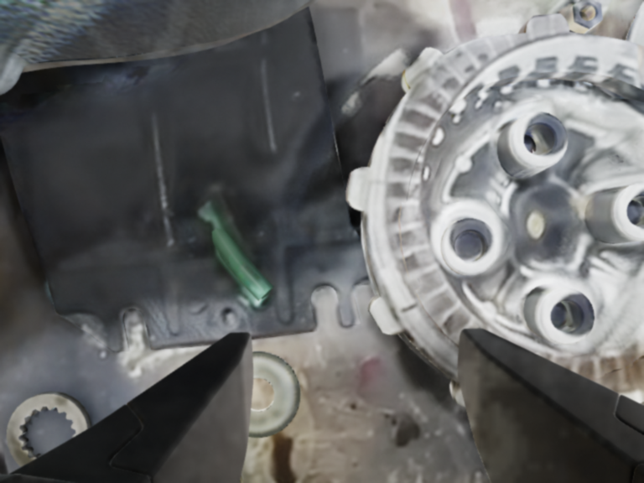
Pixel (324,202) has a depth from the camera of 19 centimeters.
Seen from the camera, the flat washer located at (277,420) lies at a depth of 20 centimeters.
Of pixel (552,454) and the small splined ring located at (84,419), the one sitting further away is the small splined ring located at (84,419).
